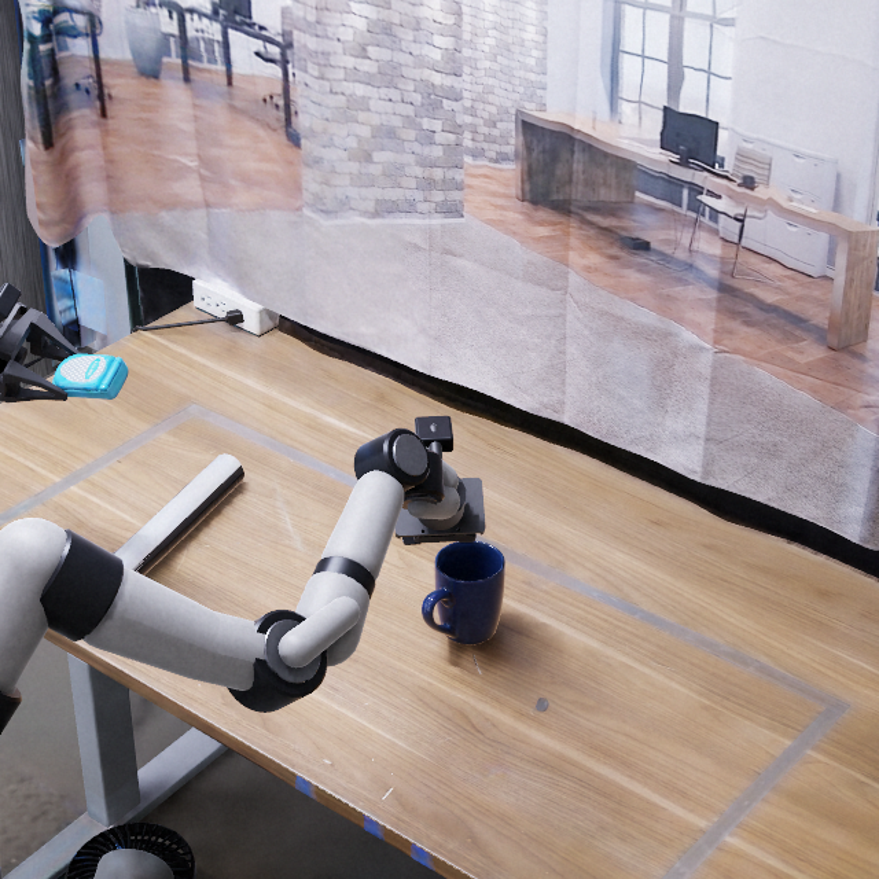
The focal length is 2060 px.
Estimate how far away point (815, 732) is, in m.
2.354
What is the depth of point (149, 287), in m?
3.290
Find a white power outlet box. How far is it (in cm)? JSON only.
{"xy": [220, 301], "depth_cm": 310.7}
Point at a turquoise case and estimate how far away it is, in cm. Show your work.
Pixel: (74, 370)
Endpoints: (54, 373), (126, 378)
Size in pixels = √((126 - 54)² + (378 - 373)²) = 72 px
Physical size ≈ 8.6 cm
Depth = focal length × physical size / size in pixels = 2060 × 8.6 / 72 = 246.1 cm
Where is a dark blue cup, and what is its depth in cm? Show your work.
Pixel: (480, 570)
Endpoints: (452, 641), (480, 541)
Size in pixels = √((480 - 452)² + (641 - 541)²) = 104 px
Physical size ≈ 12.5 cm
Depth = focal length × physical size / size in pixels = 2060 × 12.5 / 104 = 247.6 cm
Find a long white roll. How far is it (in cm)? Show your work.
Pixel: (181, 517)
Endpoints: (169, 501), (193, 527)
Size in pixels = √((193 - 169)² + (527 - 501)²) = 35 px
Physical size ≈ 4.6 cm
Depth = focal length × physical size / size in pixels = 2060 × 4.6 / 35 = 270.7 cm
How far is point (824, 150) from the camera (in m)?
2.323
